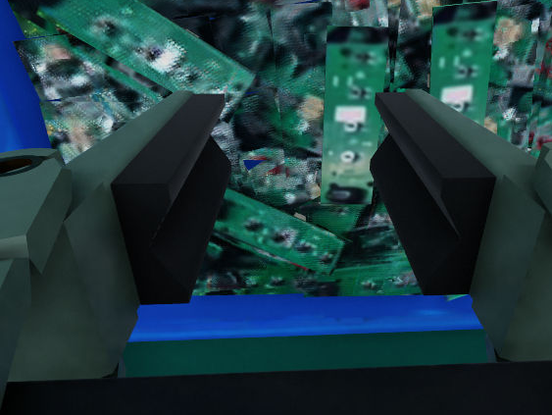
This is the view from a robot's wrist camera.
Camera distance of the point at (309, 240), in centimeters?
20.8 centimeters, roughly.
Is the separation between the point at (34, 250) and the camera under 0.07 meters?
yep
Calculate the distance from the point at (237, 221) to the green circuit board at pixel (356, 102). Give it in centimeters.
The distance is about 8.4 centimeters.
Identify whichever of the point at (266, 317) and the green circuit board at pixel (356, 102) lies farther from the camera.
The point at (266, 317), I'd say.
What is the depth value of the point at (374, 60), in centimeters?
Close to 15.9 centimeters.
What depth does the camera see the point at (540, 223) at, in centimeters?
The camera is 4.2 centimeters from the point at (540, 223).
